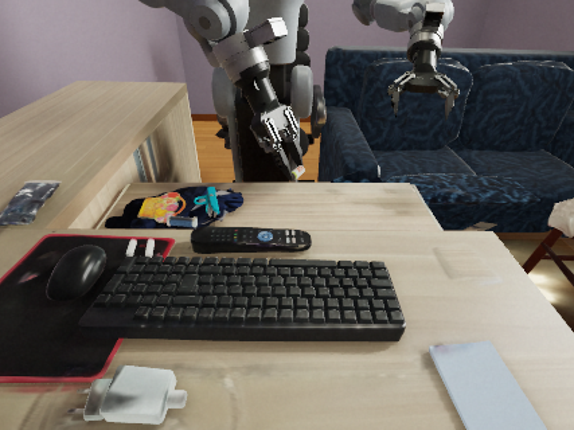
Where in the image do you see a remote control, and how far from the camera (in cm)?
(246, 241), 53.6 cm

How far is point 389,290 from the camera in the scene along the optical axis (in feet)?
1.466

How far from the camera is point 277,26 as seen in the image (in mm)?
522

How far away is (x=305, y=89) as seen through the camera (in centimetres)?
91.7

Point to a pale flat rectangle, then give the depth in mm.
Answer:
[473, 391], 354 mm

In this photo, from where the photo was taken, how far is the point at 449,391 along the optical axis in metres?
0.357

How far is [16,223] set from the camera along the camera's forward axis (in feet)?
1.969

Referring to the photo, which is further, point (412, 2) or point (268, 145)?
point (412, 2)

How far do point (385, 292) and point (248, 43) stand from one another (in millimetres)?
430

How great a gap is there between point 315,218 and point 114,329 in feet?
1.518

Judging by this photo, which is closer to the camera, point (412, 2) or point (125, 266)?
point (125, 266)

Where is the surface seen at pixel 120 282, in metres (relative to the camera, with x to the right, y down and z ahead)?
(-0.219, 0.089, 0.461)

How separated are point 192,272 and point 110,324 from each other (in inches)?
4.46

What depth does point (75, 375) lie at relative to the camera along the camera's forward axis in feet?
1.239

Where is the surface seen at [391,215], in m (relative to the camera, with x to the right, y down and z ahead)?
(0.240, 0.002, 0.777)

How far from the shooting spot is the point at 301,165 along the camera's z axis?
0.655 metres

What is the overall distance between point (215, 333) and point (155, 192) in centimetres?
53.9

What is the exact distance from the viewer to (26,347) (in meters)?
0.406

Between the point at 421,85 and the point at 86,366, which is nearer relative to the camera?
the point at 86,366

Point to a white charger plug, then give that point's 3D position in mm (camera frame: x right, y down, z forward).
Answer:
[128,395], at (-151, 173, 335)

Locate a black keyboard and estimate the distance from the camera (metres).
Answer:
[176,315], 0.411 metres

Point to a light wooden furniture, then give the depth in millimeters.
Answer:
(175,153), 1268 millimeters
